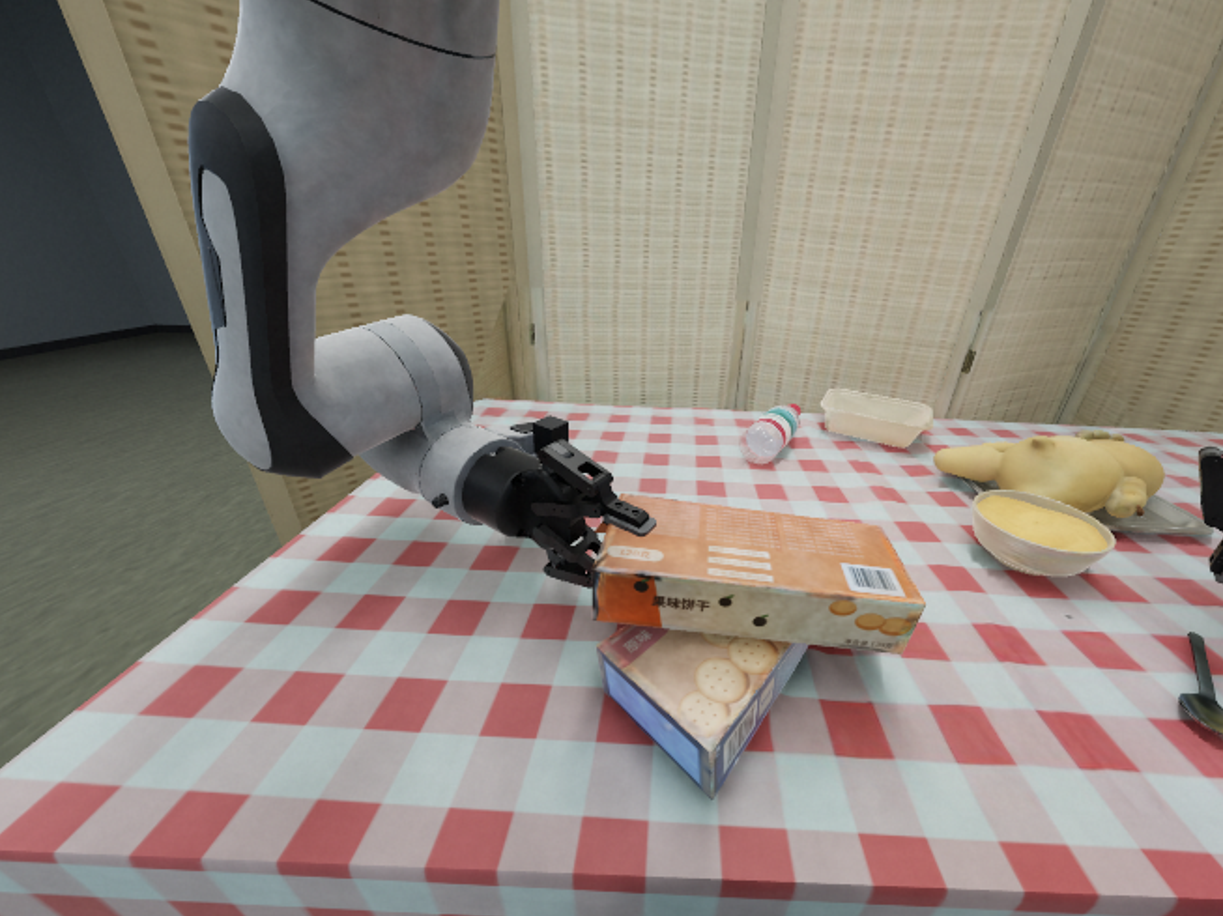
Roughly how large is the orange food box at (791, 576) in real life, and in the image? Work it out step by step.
Actual size ~ 22.2 cm
Opposite edges: (596, 555), (919, 591)
Size in the image = sqrt((919 - 596)**2 + (591 - 555)**2) = 325 px
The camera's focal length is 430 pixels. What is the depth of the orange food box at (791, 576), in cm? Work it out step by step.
Depth = focal length * actual size / size in the image = 430 * 22.2 / 325 = 29.4 cm
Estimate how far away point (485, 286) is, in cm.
81.9
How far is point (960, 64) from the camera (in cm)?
73.4
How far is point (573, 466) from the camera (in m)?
0.33
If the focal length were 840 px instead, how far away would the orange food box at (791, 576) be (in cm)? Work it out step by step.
Depth = focal length * actual size / size in the image = 840 * 22.2 / 325 = 57.4 cm
